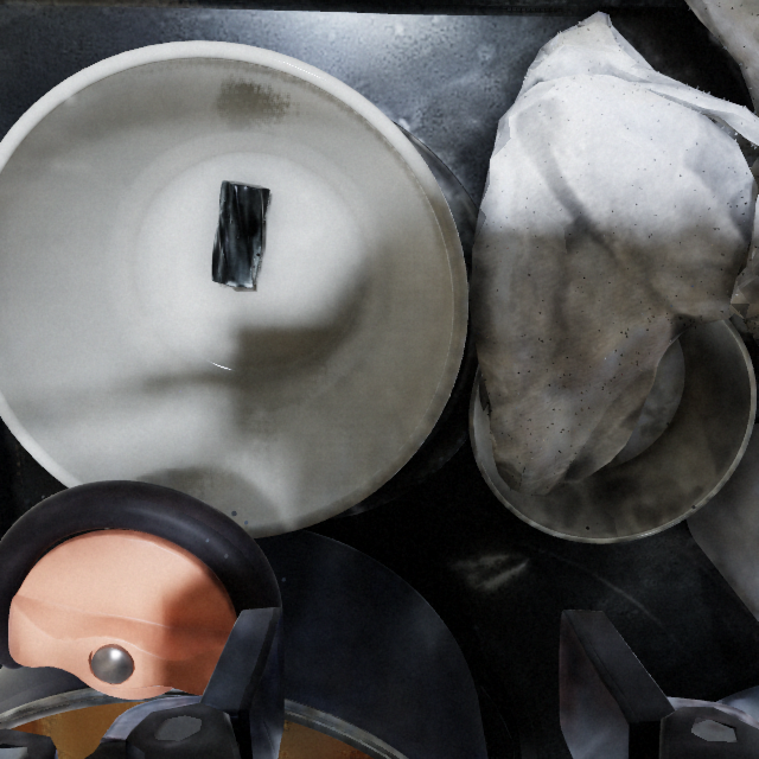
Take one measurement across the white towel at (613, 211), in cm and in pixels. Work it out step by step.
Real size ≈ 16.3 cm
Endpoints: (613, 26), (613, 458)
Size in the image = 458 − 26 = 432 px
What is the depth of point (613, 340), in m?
0.276
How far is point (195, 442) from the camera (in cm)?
29.8
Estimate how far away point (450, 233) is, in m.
0.230
